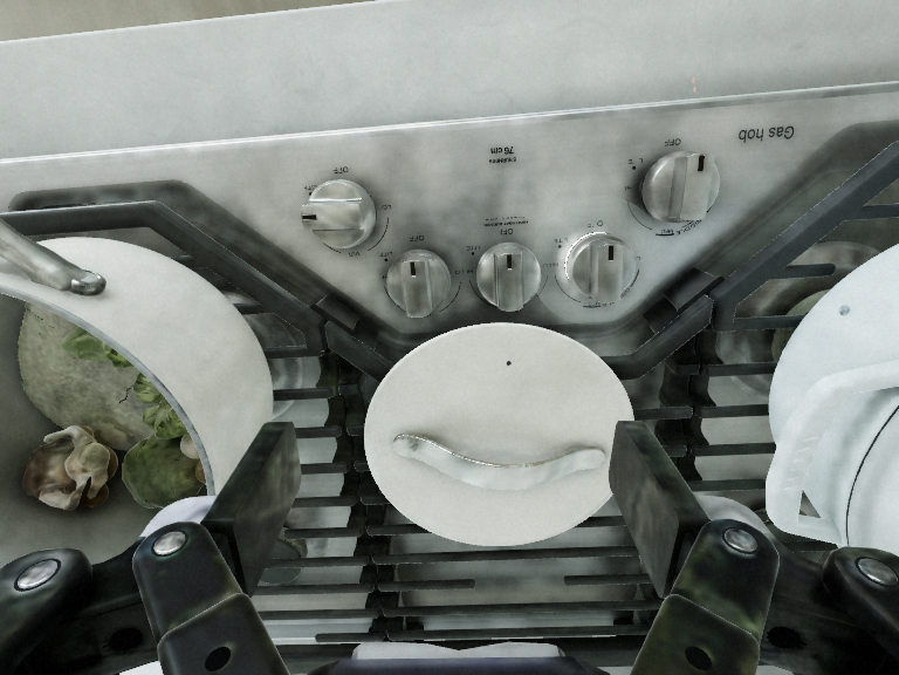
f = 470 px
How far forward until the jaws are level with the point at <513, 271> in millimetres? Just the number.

170

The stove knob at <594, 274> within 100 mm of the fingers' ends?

no

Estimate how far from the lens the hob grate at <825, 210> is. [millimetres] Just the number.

284

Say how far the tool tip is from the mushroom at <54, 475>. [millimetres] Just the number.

318

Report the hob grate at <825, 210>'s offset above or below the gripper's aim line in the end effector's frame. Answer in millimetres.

38 up

